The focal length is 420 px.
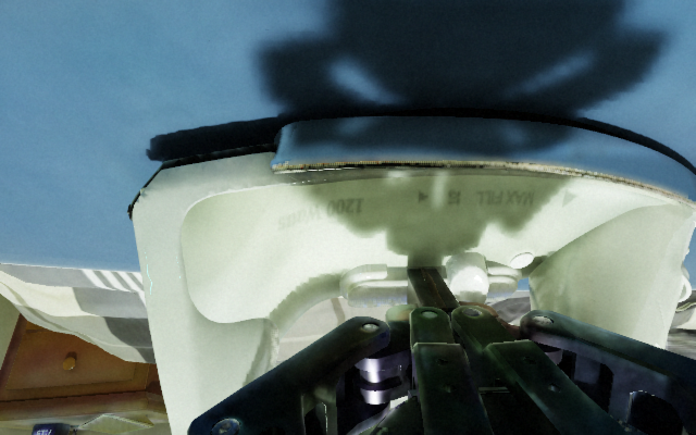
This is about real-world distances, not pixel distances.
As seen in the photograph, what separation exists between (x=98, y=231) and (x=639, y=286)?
25.4cm

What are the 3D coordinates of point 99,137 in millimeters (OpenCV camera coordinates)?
(-96, -31, 163)

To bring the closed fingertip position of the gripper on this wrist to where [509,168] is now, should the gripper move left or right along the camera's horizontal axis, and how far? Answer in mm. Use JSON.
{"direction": "right", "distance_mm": 27}

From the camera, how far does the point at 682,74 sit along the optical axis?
15.0 cm

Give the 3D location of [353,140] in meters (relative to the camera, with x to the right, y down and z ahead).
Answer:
(0.002, -0.027, 0.148)

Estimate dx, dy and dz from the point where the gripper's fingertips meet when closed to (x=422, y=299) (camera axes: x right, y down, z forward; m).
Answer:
(-0.005, -0.003, -0.031)

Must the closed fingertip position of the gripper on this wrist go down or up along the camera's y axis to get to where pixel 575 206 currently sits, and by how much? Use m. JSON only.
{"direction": "up", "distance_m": 0.034}

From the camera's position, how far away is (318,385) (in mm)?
97

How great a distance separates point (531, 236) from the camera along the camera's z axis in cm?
15.9

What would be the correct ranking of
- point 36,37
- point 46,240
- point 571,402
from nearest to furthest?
1. point 571,402
2. point 36,37
3. point 46,240

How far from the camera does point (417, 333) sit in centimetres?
11.2

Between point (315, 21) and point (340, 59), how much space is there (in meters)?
0.016

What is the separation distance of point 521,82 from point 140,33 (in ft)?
0.412

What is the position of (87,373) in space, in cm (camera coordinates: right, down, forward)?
(-95.1, 57.0, 154.6)

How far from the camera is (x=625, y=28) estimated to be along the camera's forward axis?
13.2 cm

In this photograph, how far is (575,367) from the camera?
11.6 cm

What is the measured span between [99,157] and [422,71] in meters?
0.133

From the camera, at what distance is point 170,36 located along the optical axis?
0.419 feet

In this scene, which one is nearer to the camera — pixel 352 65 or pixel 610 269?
pixel 352 65

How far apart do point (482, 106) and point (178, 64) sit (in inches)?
4.25

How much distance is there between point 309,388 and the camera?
94 mm

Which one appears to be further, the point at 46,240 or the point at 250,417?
the point at 46,240

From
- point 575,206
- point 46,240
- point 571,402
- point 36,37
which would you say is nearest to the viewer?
point 571,402

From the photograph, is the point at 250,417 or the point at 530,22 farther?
the point at 530,22

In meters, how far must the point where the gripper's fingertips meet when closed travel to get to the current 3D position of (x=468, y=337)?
0.057

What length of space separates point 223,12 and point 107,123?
68 millimetres

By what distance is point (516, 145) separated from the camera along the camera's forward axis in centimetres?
15.2
